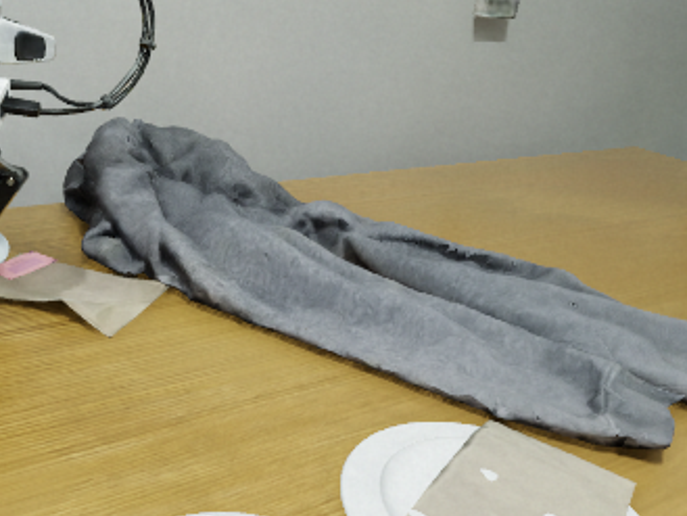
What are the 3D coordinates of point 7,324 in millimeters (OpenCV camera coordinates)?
(-277, 55, 601)

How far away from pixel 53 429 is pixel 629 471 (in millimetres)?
396

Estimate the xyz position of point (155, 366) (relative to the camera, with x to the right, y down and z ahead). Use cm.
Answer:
(-14.7, 8.5, 58.7)

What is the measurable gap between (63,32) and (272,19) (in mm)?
326

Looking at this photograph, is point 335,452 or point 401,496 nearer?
point 401,496

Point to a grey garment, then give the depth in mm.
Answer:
(140,189), 767 mm

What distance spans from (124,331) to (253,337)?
0.362ft

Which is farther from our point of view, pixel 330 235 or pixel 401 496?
pixel 330 235

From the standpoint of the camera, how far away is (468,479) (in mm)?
517

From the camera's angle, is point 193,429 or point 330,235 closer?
point 193,429

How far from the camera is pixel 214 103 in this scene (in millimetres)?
1147

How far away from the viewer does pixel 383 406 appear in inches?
23.57

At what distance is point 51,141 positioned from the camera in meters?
1.001

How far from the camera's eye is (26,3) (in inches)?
35.93

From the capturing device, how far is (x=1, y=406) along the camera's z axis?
501 mm

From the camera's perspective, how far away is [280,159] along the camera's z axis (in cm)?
127.1

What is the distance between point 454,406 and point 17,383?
1.077ft

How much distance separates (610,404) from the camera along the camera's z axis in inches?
24.86
